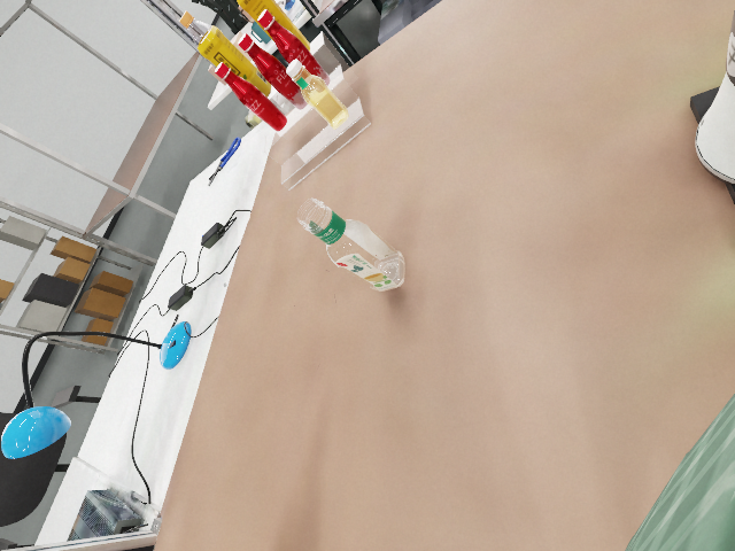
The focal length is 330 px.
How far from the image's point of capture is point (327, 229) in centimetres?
42.9

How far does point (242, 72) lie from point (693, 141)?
88.4 centimetres

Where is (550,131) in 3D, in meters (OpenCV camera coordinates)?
(0.267, -0.210, 0.485)

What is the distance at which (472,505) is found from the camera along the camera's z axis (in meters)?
0.359

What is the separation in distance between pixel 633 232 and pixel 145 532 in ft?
3.187

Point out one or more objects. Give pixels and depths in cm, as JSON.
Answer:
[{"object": "blue lamp", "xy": [48, 426], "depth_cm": 73.9}, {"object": "clear bottle", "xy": [365, 247], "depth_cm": 46.3}, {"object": "red bottle", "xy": [249, 96], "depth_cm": 80.3}]

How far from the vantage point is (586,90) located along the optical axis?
0.476 meters

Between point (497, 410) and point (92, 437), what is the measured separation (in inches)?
52.90

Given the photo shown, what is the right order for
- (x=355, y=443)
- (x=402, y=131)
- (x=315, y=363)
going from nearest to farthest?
(x=355, y=443) < (x=315, y=363) < (x=402, y=131)

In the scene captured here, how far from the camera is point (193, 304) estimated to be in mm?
1036

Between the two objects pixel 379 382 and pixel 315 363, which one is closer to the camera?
pixel 379 382

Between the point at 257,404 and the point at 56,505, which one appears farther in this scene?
the point at 56,505

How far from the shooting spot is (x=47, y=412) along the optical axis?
2.473 feet

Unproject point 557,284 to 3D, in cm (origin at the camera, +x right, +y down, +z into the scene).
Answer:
(22.6, 1.0, 39.6)

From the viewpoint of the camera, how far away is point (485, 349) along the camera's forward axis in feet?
1.370

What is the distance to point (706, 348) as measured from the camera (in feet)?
0.977

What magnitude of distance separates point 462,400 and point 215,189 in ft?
4.243

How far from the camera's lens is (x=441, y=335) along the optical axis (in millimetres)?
462
